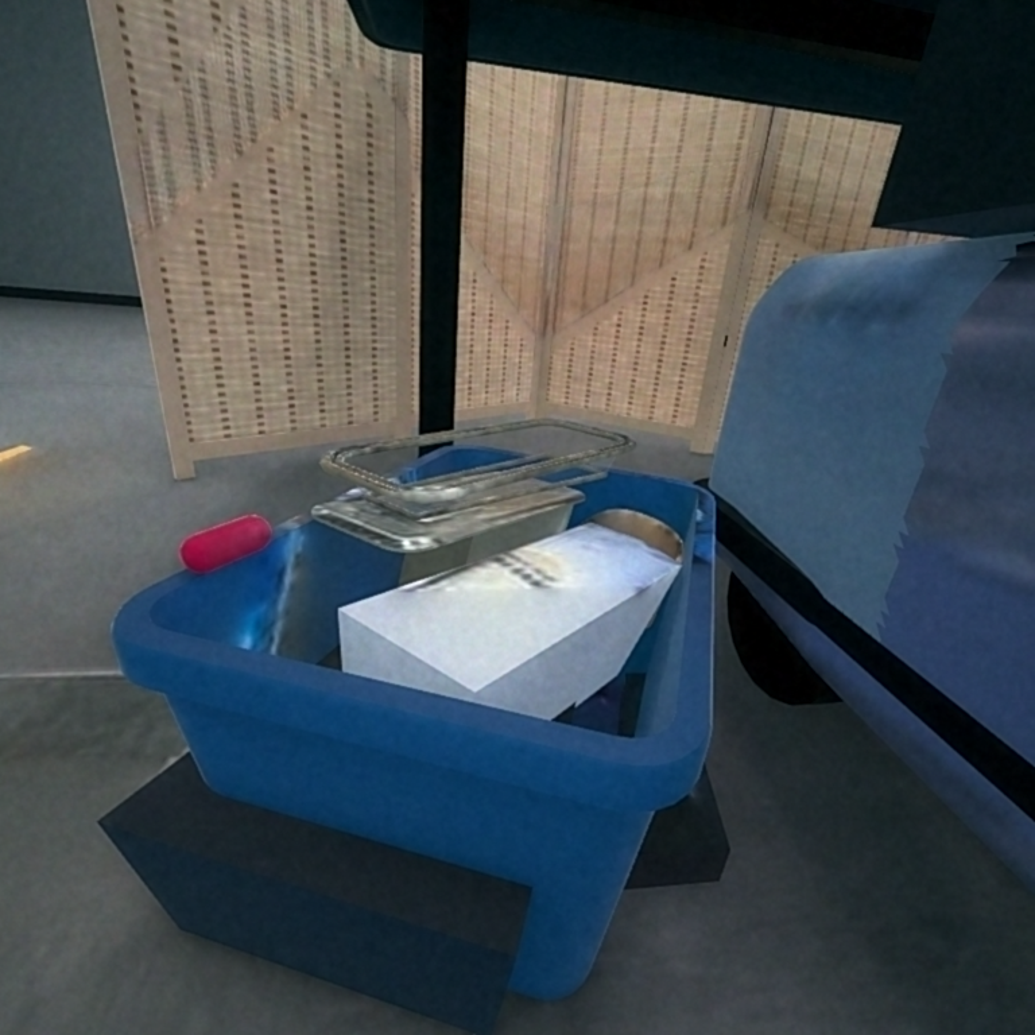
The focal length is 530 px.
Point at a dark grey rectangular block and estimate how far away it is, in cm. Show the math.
Position in the image: (391, 953)
Edges: (110, 811), (512, 970)
Size in the image = √((512 - 110)² + (970 - 811)²) = 432 px
Actual size ≈ 20.0 cm
Distance = focal length · actual size / size in the image = 530 · 20.0 / 432 = 24.5 cm
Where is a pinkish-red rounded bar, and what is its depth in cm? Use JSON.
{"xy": [198, 553], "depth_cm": 25.7}
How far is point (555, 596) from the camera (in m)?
0.307
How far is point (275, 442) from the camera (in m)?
1.025
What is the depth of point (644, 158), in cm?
125.7
